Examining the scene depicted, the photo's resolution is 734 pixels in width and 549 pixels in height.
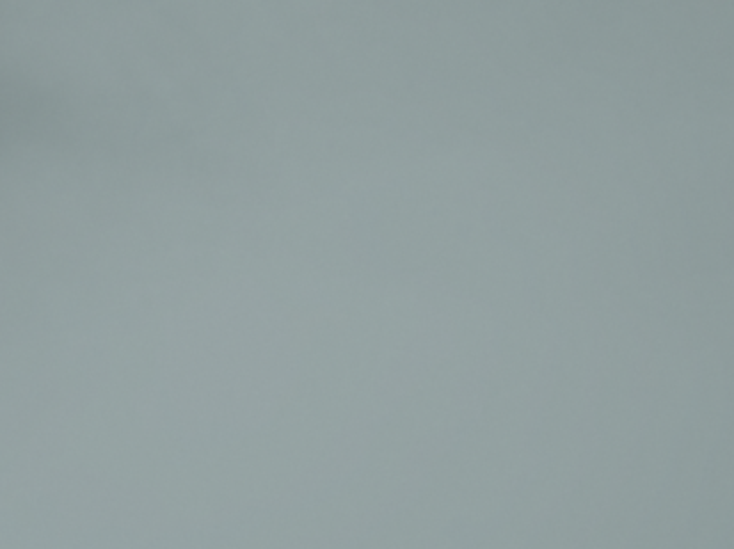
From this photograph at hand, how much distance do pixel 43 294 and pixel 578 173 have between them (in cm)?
11.6

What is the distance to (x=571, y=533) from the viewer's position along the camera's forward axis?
184 millimetres

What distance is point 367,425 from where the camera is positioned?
0.169 m

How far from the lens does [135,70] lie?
0.161 meters

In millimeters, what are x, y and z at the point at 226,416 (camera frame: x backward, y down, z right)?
(-157, 23, -23)

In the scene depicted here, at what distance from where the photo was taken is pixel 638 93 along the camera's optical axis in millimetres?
218

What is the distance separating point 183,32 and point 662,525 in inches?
5.33

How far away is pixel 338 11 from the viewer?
18.4 centimetres

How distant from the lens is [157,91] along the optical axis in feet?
0.533

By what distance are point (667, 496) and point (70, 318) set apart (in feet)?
0.409

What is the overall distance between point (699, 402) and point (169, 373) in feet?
0.384

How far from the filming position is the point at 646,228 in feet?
0.690

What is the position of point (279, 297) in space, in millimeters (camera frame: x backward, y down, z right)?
(-166, 4, -15)

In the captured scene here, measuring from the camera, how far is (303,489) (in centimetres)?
16.1

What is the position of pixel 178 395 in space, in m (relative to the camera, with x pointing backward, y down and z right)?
(-0.154, 0.019, -0.031)

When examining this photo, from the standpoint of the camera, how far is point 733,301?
21.8 cm
